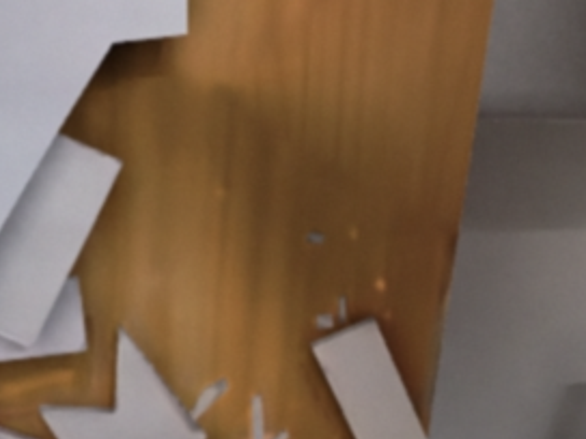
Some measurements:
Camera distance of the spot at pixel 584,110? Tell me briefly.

Maybe 83.6 cm.

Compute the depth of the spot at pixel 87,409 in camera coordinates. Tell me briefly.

About 25.5 cm.

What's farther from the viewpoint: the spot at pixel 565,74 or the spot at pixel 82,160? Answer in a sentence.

That's the spot at pixel 565,74.

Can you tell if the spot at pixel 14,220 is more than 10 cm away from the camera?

yes

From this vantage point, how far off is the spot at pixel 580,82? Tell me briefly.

About 81.8 cm.

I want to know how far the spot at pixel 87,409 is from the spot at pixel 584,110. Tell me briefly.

Roughly 68.7 cm.

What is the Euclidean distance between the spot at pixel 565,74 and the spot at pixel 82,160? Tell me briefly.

About 67.1 cm, straight-line.

